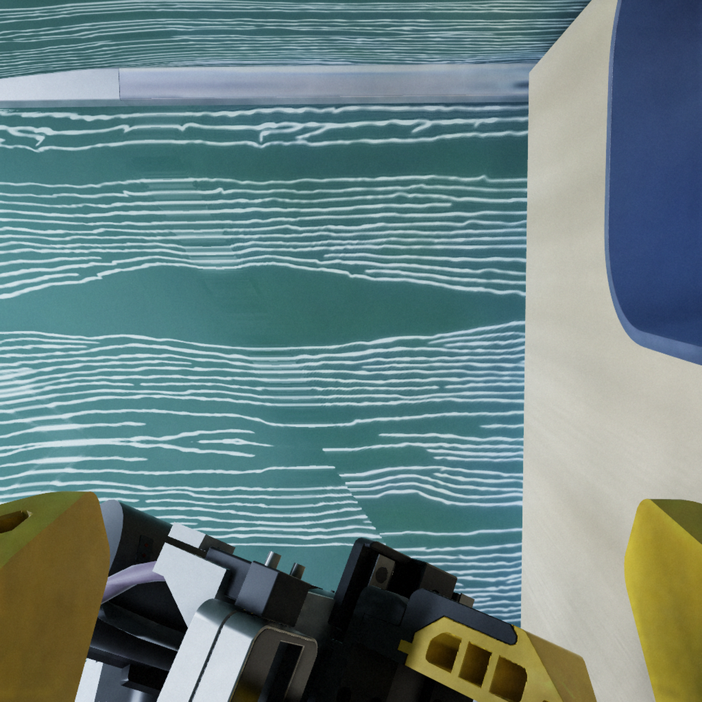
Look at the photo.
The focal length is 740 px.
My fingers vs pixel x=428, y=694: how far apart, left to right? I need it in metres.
0.026 metres to the right
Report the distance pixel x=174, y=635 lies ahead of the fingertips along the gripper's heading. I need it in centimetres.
11.6 centimetres
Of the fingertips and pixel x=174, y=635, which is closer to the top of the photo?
the fingertips
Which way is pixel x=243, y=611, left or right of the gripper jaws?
left
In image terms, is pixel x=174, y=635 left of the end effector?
yes
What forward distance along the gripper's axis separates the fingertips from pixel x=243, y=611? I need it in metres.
0.079 metres
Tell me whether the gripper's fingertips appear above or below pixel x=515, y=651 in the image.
above
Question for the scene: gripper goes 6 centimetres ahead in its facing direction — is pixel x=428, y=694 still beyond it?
yes
